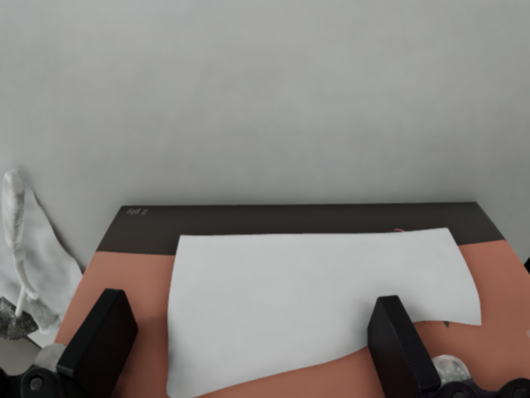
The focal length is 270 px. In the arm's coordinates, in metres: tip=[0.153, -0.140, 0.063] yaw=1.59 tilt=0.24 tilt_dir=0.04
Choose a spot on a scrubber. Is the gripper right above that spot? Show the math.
Scrubber: pixel (15, 187)
Where the gripper would land: (250, 248)
Offset right in the image ≈ -0.156 m
Offset up in the image ≈ 0.016 m
Image right, in the arm's axes = (cos(yaw), sin(yaw)) = (cos(1.59), sin(1.59)) = (-0.019, 1.000)
Image up, in the arm's axes = (-sin(yaw), cos(yaw)) = (-1.000, -0.019)
Move = offset right · image right + offset up · image up = -0.156 · (-0.019, 1.000) + 0.016 · (-1.000, -0.019) = (-0.013, -0.156) m
New position = tip + move = (0.153, -0.140) + (-0.013, -0.156) = (0.140, -0.296) m
Length of the move = √((-0.013)² + (-0.156)²) = 0.157 m
Lined up (within 0.02 m)? 0.157 ≥ 0.02, so no
